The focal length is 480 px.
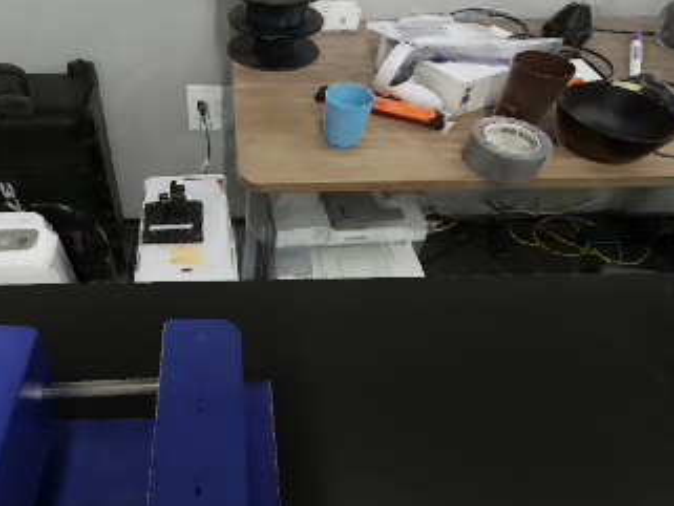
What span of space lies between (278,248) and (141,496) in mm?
1113

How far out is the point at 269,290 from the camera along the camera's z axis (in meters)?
0.272

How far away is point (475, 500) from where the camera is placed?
0.224 m

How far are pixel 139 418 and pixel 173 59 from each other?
1.171 meters

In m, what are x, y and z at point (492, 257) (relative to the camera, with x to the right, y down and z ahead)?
(0.454, -0.002, 1.747)

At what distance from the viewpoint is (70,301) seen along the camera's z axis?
0.239 m

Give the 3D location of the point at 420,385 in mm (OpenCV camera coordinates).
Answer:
(33, 62, 254)

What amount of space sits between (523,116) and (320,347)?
28.73 inches

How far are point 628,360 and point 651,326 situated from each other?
0.031 m

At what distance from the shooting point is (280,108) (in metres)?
0.855

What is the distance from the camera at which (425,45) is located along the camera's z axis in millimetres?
910

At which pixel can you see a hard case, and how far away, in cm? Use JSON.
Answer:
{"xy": [5, 114], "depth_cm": 91.9}

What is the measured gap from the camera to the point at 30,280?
2.909 ft

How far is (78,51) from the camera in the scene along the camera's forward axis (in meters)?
1.071

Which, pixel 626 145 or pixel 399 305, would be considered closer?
pixel 399 305

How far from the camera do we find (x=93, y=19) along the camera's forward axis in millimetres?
1026
